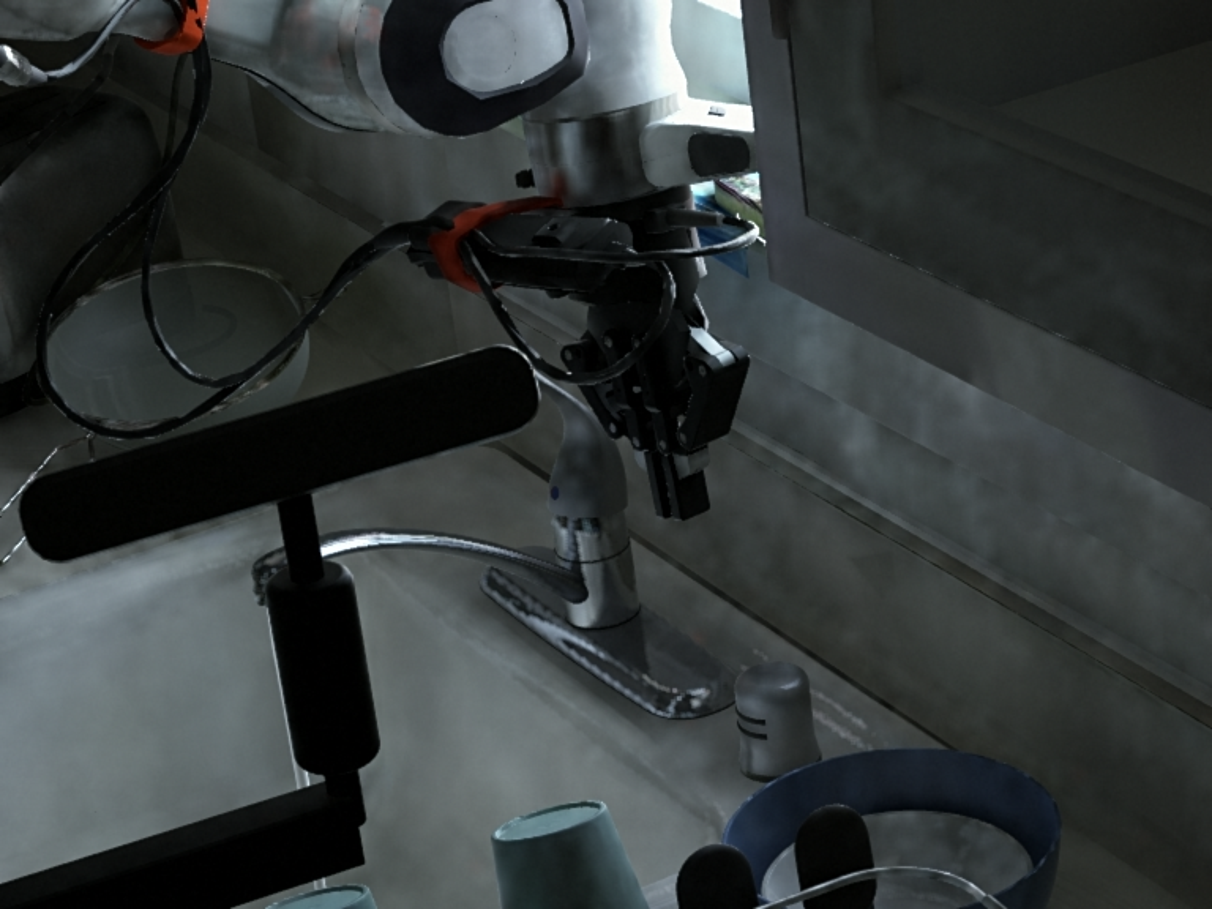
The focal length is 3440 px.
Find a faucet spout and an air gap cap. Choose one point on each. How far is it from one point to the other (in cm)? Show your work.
Faucet spout: at (504, 556), depth: about 198.0 cm
Air gap cap: at (758, 709), depth: about 187.3 cm
Offset in the image plane: about 16.3 cm
Depth offset = 198.0 - 187.3 = 10.7 cm
Straight-line distance = sqrt(offset in the image plane^2 + depth offset^2) = sqrt(16.3^2 + 10.7^2) = 19.5 cm
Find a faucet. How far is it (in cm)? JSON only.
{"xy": [609, 632], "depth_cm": 204.4}
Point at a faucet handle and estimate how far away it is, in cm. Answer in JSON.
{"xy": [584, 478], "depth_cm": 201.4}
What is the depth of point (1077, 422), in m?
1.147
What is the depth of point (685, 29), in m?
2.203
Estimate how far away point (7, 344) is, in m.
2.512
